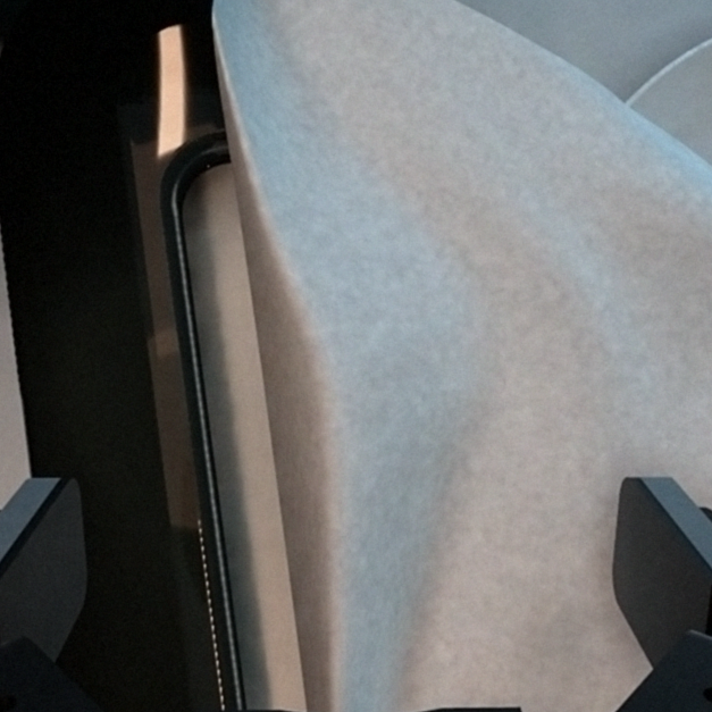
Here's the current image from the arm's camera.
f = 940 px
Q1. Is the spot at column 103, row 698 further away from the camera than the spot at column 642, row 279? Answer yes or no.
A1. Yes

Q2. The spot at column 533, row 293 further away than the spot at column 33, row 27? Answer yes or no.
A2. No

Q3. Let me know the depth of the spot at column 41, row 10. Reply in plain English.
A3. I'd say 0.220 m.

